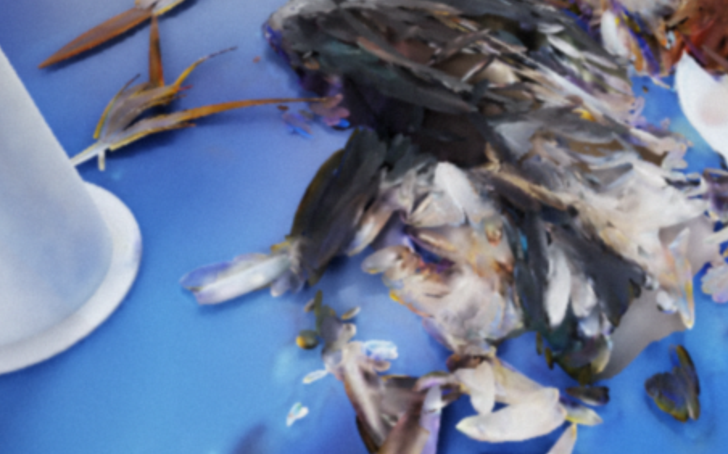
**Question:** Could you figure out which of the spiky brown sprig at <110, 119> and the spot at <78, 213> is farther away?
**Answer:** spiky brown sprig at <110, 119>

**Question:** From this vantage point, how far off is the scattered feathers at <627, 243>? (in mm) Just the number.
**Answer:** 237

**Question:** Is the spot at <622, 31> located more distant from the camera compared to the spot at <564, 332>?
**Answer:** yep

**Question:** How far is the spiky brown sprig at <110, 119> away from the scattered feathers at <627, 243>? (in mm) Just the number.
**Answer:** 264

